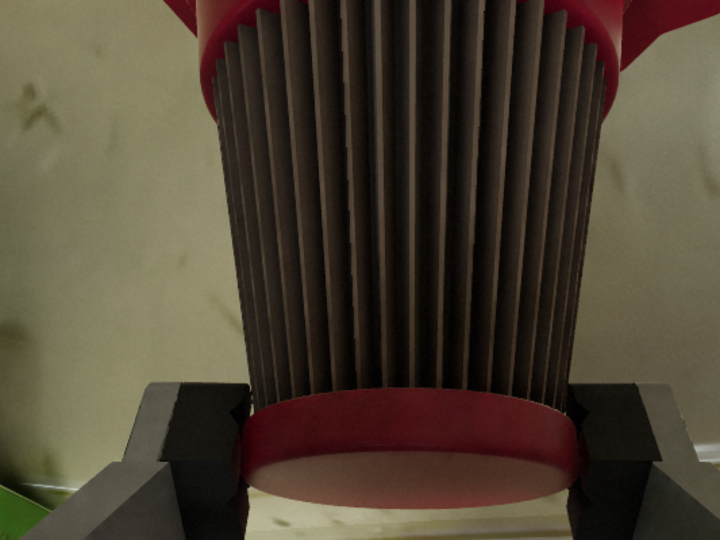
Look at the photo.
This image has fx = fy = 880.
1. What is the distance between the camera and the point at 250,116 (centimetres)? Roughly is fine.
13
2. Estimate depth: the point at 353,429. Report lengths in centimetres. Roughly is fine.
11
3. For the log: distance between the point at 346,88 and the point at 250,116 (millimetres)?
17
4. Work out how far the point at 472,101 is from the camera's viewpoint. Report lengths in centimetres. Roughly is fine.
12
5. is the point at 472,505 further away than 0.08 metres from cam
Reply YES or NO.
YES
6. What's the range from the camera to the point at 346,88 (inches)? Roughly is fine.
5
